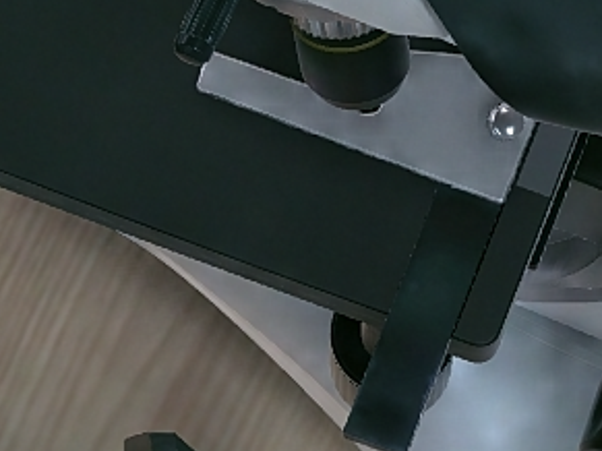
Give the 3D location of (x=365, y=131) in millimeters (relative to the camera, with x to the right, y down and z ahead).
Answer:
(13, -20, 1087)

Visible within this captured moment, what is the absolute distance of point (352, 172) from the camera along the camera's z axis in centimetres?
108.7

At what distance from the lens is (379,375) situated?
1.076 m

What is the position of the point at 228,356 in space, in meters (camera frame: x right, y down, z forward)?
(-0.018, 0.032, 1.262)

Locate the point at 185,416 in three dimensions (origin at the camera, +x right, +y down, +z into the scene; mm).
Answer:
(-28, 47, 1259)

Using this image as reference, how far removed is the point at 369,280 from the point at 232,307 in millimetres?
139

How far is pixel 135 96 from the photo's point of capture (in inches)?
42.95

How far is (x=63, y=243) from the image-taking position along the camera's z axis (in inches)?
49.98

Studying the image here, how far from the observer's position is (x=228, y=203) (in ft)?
3.560

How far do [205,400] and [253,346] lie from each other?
0.058 feet

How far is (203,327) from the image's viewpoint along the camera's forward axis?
1.264 metres

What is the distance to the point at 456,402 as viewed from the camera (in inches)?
47.34

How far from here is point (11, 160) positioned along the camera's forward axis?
1.088 m

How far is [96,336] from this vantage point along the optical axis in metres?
1.264
